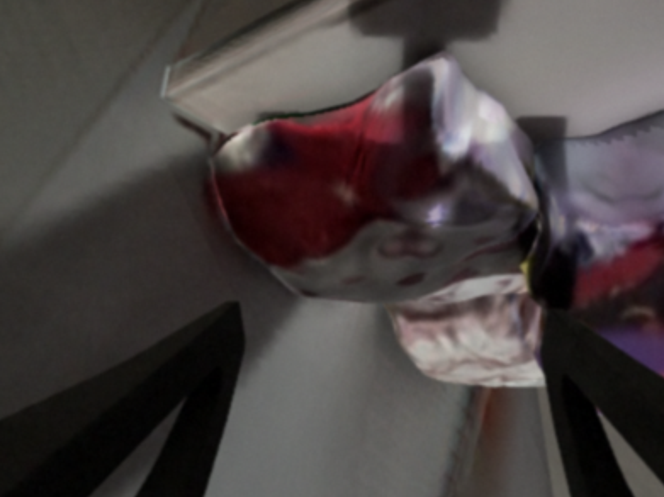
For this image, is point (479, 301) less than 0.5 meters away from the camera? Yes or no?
yes
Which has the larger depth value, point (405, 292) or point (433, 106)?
Point (405, 292) is further away.
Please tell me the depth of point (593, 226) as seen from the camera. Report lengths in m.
Roughly 0.172 meters.
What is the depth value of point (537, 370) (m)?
0.238 meters.
